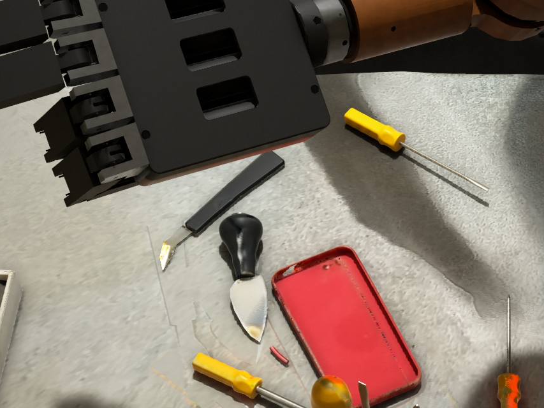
Input: I want to know how far the red phone case seen at (362,331) is from the camera. Answer in meters.
Output: 1.22 m, roughly.
Input: I want to know how far the yellow screwdriver seen at (238,378) is from the camera. Answer in meters.
Output: 1.19 m, roughly.
Input: I want to know how far the slim knife seen at (219,201) is from the camera. Answer in meters.
Output: 1.30 m, roughly.
Input: I want to know how far the spot at (134,159) is from the camera. Answer in meters.
Output: 0.87 m, roughly.
Input: I want to know how far the spot at (439,266) is from the camera. Answer in meters.
Output: 1.25 m, roughly.
Input: I want to know how far the spot at (507,120) is from the camera. Answer in meters.
Output: 1.33 m, roughly.
Input: Find the depth of the spot at (462,192). Answer in meters.
Output: It's 1.29 m away.
Input: What's the depth to the spot at (474,152), in meters?
Output: Close to 1.31 m.
